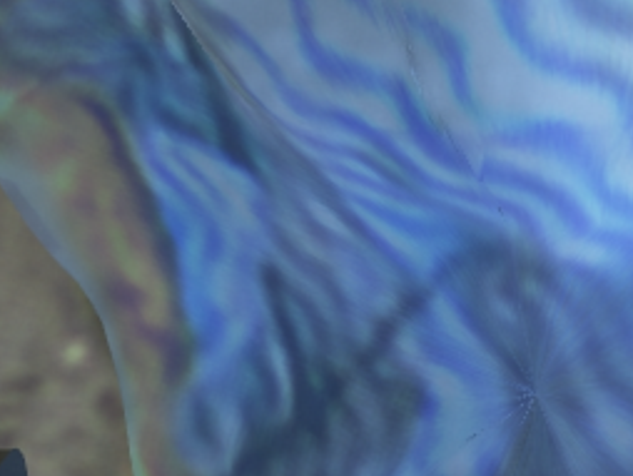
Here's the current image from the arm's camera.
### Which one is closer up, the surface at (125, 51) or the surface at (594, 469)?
I'd say the surface at (594, 469).

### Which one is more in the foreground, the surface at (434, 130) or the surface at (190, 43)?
The surface at (434, 130), I think.

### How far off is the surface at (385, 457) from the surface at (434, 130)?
roughly 5.4 centimetres

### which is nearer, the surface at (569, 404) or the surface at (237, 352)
That would be the surface at (569, 404).

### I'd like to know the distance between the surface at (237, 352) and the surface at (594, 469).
5.2 centimetres

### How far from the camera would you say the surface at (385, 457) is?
The depth is 17.5 centimetres.

